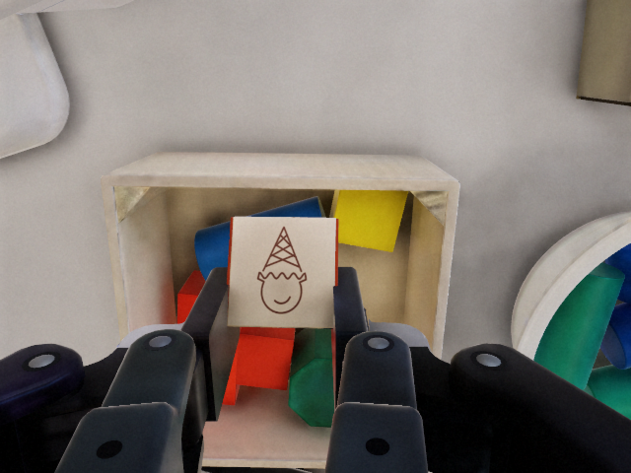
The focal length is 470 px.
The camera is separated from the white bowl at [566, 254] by twenty-one centimetres.
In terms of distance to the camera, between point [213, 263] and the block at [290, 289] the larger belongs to point [213, 263].
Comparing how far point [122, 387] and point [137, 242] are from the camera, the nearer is point [122, 387].
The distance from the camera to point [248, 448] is twenty-one centimetres.
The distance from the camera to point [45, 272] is twenty-five centimetres.
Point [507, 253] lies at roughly twenty-four centimetres from the camera.
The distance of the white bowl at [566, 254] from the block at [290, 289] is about sixteen centimetres.
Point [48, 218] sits twenty-four centimetres from the camera.
